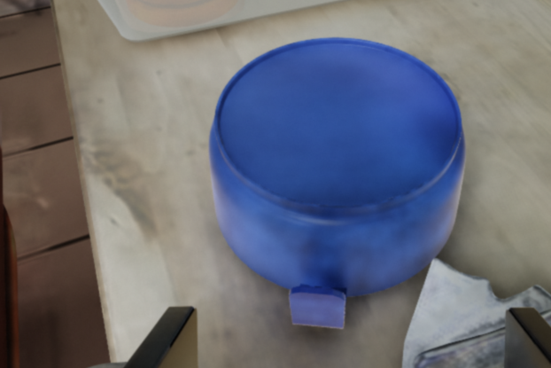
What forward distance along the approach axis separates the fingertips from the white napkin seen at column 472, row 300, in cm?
Approx. 3.6 cm.

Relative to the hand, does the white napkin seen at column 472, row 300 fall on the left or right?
Going by the photo, right.

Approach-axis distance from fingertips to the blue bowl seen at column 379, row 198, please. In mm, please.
It's 25 mm.

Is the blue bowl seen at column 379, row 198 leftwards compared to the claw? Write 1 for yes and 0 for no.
0

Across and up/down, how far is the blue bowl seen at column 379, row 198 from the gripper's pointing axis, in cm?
Shift 1.1 cm to the right and 3.2 cm up.

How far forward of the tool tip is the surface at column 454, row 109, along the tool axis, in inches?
2.2 in.

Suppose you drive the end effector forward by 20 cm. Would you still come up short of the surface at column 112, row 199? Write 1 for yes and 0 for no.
0

